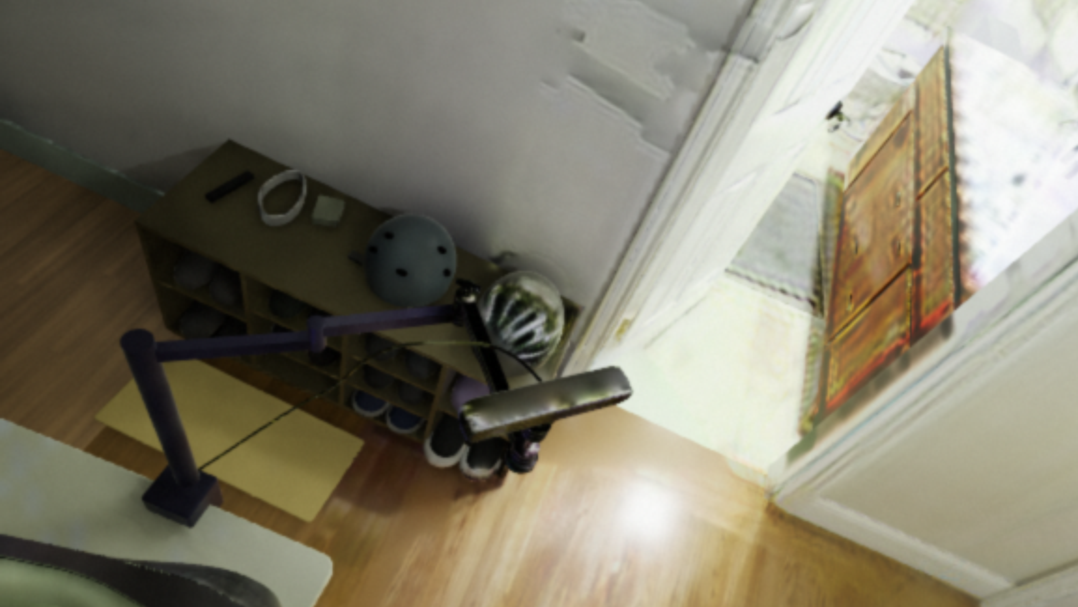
I need the width of the grey-green helmet near [415, 249]. [m] 0.23 m
How far into the scene is the grey-green helmet near [415, 249], counting from the camera in m? 1.59 m
